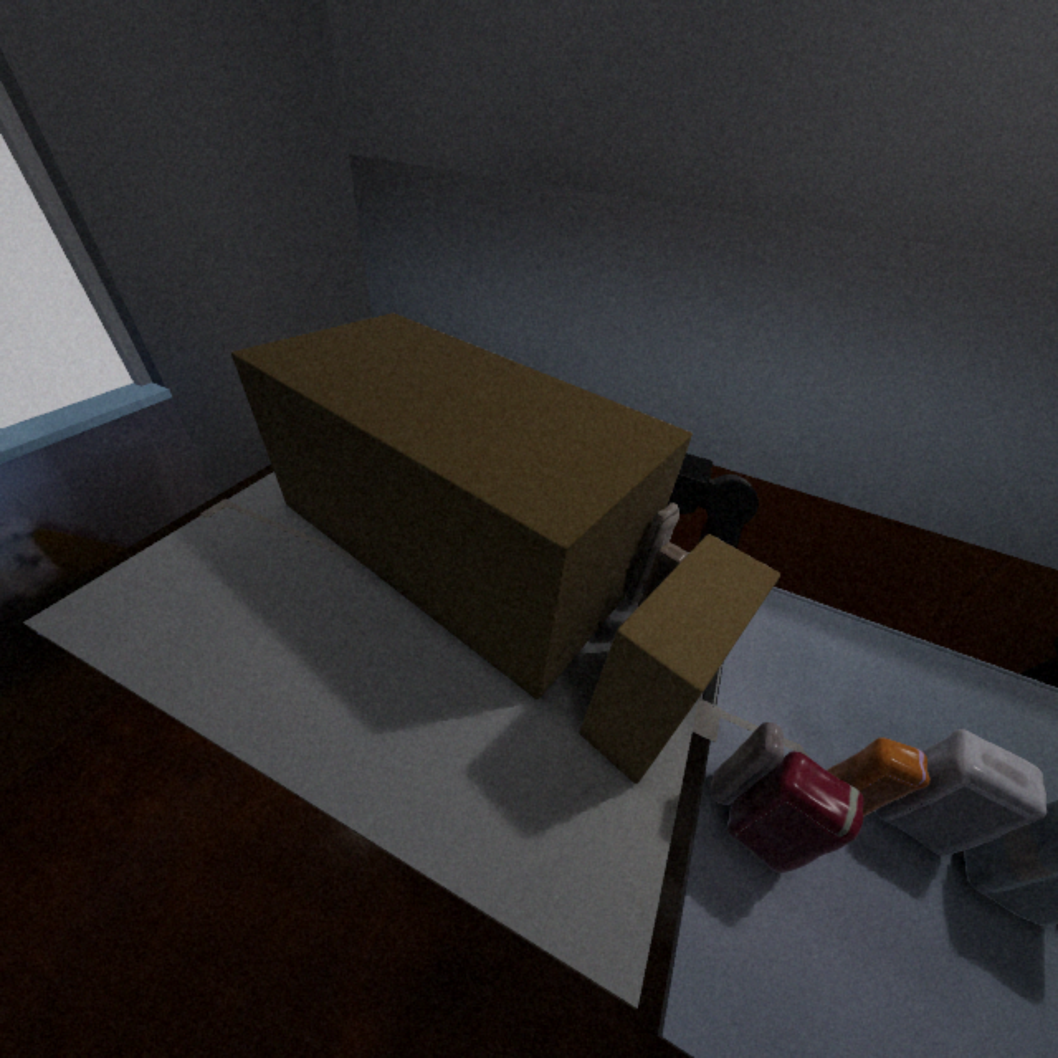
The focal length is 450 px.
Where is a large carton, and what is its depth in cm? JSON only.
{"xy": [437, 435], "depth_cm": 53.8}
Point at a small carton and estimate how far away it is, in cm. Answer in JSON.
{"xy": [655, 670], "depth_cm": 41.3}
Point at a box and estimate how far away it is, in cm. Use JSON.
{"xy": [728, 782], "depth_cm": 49.5}
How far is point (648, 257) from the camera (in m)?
1.681
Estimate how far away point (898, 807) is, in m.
0.504
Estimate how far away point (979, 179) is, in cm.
123.8
